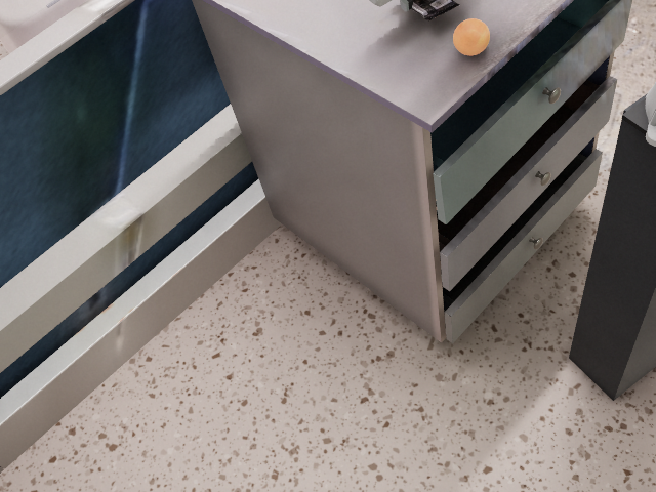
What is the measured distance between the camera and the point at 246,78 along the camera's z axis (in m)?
1.581

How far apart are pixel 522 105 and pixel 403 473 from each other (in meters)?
0.875

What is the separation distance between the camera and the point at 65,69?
60.06 inches

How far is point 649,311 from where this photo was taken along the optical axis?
141.9 centimetres

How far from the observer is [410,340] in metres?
1.928

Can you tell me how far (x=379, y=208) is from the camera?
5.061 feet

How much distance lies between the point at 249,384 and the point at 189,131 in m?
0.648

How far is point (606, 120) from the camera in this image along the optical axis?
5.746ft

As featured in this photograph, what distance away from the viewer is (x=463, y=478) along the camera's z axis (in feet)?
5.637

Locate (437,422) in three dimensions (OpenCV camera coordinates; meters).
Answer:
(0.256, 0.415, 1.799)

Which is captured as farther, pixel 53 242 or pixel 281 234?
pixel 281 234

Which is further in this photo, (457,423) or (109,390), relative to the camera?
(109,390)

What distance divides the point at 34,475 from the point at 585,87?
5.245ft

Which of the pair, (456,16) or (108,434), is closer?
(456,16)

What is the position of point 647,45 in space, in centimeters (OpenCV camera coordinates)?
(98.1, -61.6, 235.3)

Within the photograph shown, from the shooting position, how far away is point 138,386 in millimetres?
1980

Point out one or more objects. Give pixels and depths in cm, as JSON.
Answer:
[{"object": "orange", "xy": [468, 32], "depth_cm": 120.4}]

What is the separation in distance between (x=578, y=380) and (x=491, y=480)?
12.54 inches
